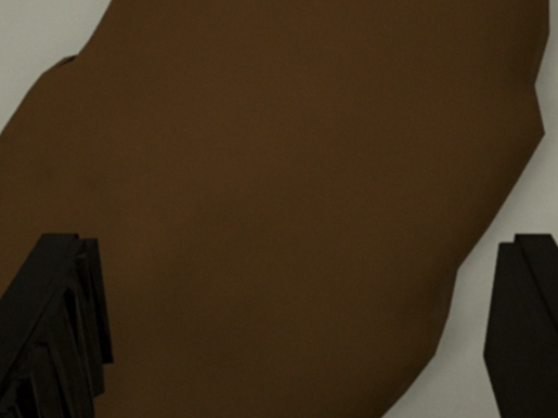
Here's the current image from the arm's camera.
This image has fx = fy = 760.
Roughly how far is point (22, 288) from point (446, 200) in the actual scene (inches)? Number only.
3.6
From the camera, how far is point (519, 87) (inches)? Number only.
6.8
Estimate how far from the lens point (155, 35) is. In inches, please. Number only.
7.2
